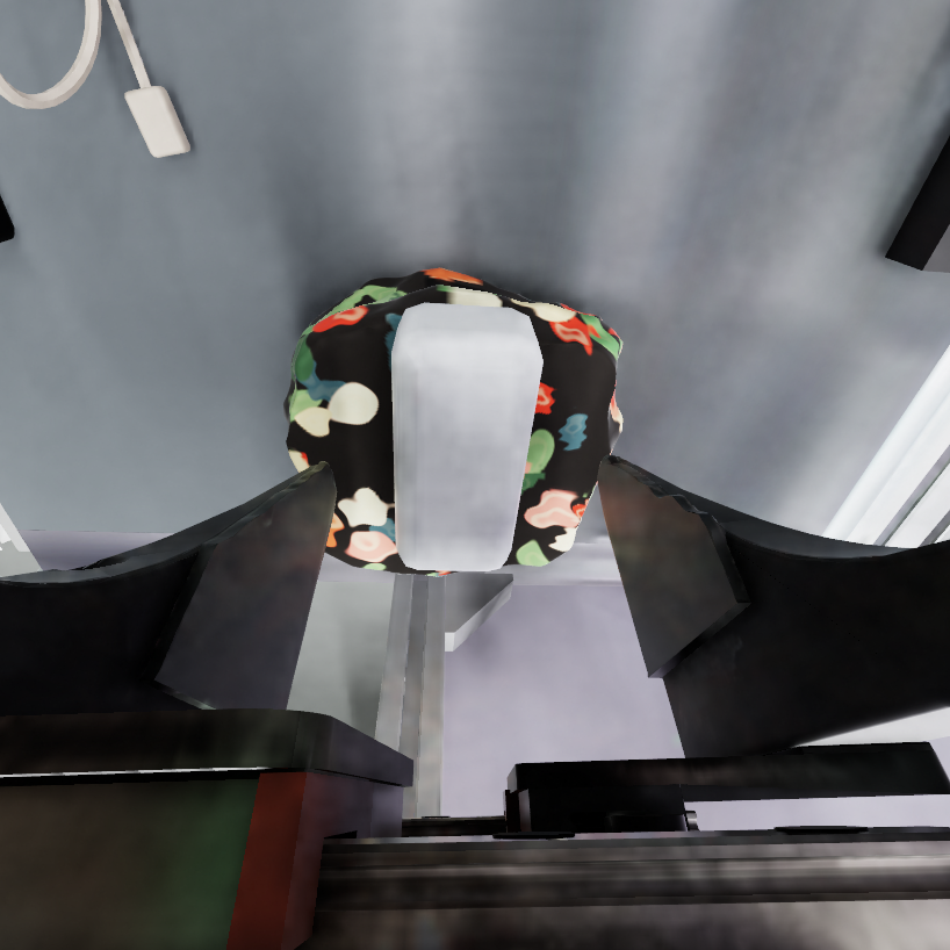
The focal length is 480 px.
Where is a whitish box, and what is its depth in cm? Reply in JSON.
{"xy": [437, 369], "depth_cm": 12.1}
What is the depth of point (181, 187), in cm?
17.0
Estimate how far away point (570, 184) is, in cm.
17.3
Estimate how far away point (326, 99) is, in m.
0.157
